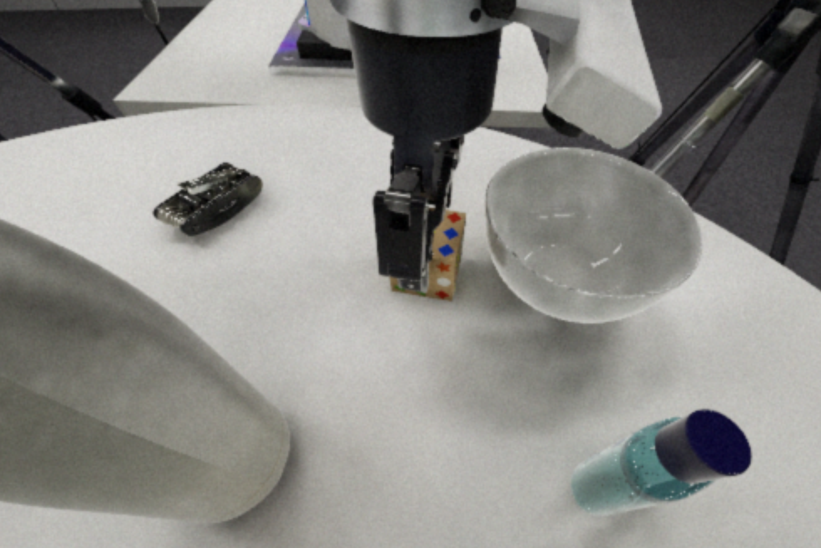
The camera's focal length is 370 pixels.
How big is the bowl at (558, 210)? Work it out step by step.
Real size ≈ 15.2 cm
Opposite edges: (485, 235), (702, 235)
Size in the image = 702 - 485 = 217 px
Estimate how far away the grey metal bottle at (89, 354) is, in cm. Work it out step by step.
Real size ≈ 7.5 cm
Opposite edges: (59, 509), (107, 269)
Size in the image = √((107 - 59)² + (509 - 269)²) = 245 px
Depth = focal length × real size / size in the image = 370 × 7.5 / 245 = 11.3 cm
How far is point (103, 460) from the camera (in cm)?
11.0
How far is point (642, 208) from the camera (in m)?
0.31
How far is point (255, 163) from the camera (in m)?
0.41
